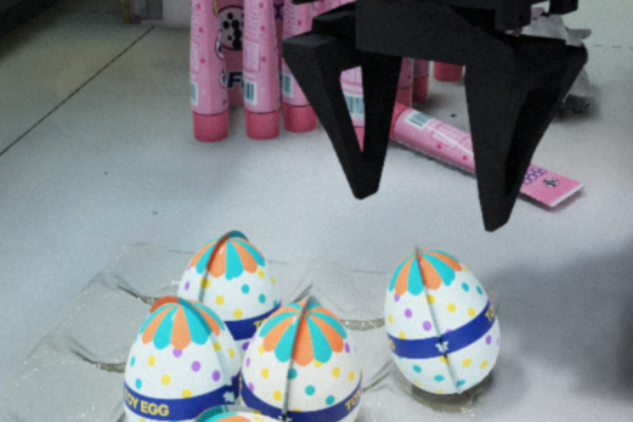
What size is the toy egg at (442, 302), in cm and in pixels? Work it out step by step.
True span ≈ 6.1 cm
Edges: (442, 252), (442, 393)
Span in the image = 393 − 252 = 141 px
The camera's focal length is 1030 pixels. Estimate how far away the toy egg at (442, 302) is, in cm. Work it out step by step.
Distance = focal length × true span ÷ span in the image = 1030 × 6.1 ÷ 141 = 44.6 cm
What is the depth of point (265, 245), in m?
0.593
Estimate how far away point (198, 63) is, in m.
0.696
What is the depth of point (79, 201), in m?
0.637
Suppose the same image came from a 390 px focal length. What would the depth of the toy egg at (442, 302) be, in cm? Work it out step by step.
Distance = focal length × true span ÷ span in the image = 390 × 6.1 ÷ 141 = 16.9 cm
